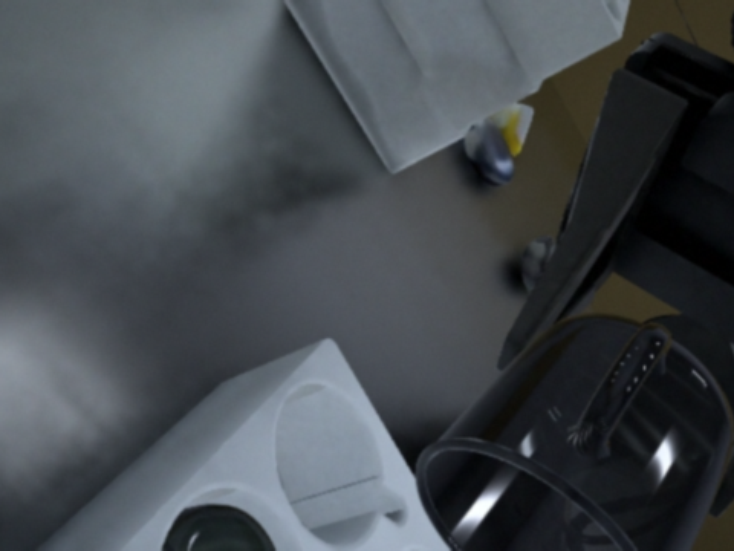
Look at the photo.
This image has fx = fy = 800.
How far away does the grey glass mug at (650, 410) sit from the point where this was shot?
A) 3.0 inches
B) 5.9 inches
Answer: B
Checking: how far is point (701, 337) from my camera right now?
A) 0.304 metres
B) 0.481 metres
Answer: B
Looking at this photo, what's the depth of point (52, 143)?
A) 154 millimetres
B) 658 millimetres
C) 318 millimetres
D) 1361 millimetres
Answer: C
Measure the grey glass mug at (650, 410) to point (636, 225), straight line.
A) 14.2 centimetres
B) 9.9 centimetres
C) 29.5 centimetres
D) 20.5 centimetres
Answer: B
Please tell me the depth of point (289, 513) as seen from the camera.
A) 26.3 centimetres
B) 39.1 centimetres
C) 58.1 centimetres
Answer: A
